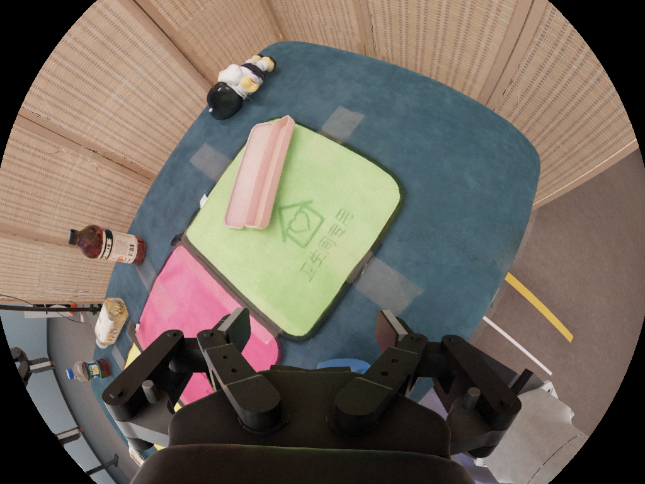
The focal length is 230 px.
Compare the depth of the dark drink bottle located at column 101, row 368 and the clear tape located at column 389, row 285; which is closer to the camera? clear tape
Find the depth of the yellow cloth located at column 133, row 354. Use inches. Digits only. 14.6
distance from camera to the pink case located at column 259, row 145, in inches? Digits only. 14.5
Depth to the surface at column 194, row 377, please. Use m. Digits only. 0.329
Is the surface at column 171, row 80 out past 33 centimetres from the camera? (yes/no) yes
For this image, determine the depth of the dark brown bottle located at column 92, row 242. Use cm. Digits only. 27.0
